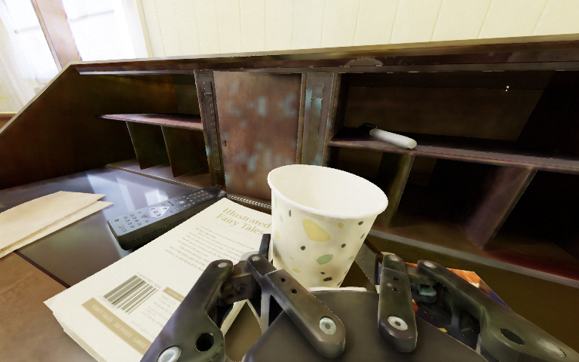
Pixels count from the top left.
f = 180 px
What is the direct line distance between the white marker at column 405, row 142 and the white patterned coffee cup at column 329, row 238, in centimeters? About 20.4 cm
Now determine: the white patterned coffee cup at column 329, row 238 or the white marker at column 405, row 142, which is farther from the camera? The white marker
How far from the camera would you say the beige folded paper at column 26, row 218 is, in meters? About 0.269 m
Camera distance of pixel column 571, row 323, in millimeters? About 172 mm
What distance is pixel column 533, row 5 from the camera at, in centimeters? About 33.0 cm
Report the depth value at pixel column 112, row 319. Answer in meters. About 0.135 m
